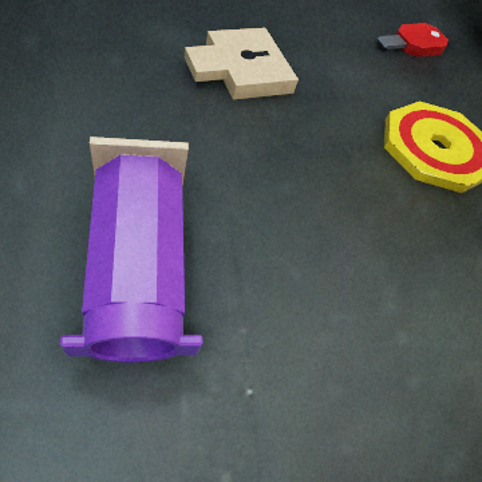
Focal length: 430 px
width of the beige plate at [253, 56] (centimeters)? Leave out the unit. 5.6
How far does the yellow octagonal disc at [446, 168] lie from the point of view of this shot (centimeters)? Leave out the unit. 21.8
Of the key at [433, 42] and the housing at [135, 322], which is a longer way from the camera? key
